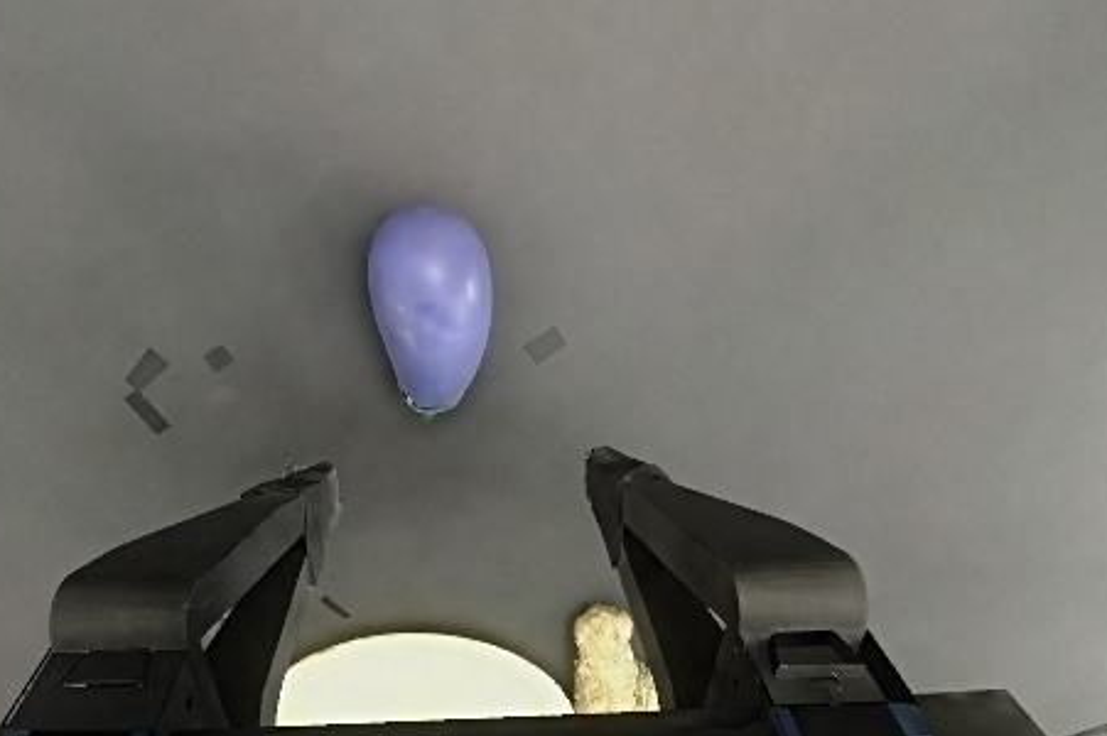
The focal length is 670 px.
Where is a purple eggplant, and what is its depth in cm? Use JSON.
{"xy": [411, 293], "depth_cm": 19.5}
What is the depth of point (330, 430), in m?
0.266
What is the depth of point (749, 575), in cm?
9.5
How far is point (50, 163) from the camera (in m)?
0.207
